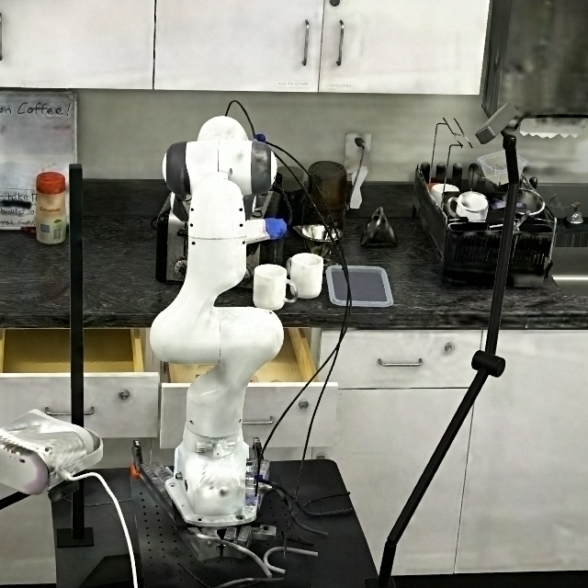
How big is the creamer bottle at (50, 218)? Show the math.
True size ≈ 13.3 cm
Edges: (50, 194), (50, 244)
Size in the image = 244 - 194 = 50 px
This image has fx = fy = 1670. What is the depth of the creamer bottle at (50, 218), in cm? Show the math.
Depth = focal length × true size / size in the image = 1670 × 13.3 / 50 = 444.2 cm
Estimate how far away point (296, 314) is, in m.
3.968
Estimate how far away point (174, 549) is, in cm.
321.3
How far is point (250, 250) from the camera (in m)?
3.848
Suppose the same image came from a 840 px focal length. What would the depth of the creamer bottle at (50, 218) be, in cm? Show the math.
Depth = focal length × true size / size in the image = 840 × 13.3 / 50 = 223.4 cm
